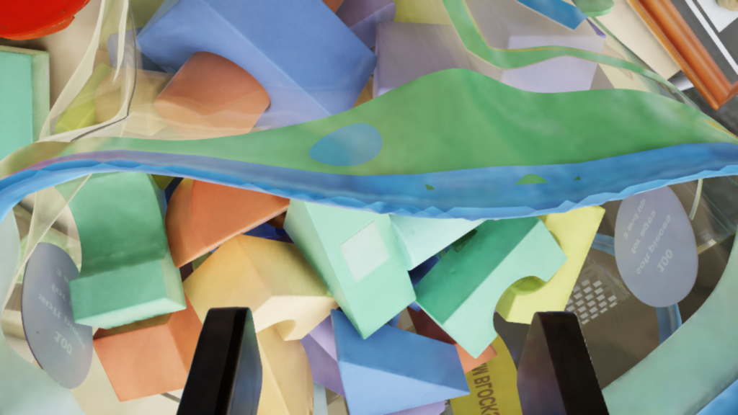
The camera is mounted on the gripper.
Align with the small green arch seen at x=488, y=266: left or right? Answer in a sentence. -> Horizontally, the small green arch seen at x=488, y=266 is offset from the gripper to the right.
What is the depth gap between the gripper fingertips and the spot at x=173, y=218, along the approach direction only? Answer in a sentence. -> To be level with the spot at x=173, y=218, the gripper must still advance 0.125 metres.
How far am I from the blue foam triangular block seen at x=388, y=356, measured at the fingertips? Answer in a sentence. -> Measured from the fingertips, the blue foam triangular block seen at x=388, y=356 is 0.201 metres away.
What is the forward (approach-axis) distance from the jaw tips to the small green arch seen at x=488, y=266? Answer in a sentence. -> Along the tool axis, the small green arch seen at x=488, y=266 sits beyond the tool tip by 0.139 metres.
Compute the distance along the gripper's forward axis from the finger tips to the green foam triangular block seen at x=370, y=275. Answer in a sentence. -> The gripper's remaining advance to be level with the green foam triangular block seen at x=370, y=275 is 0.129 metres.
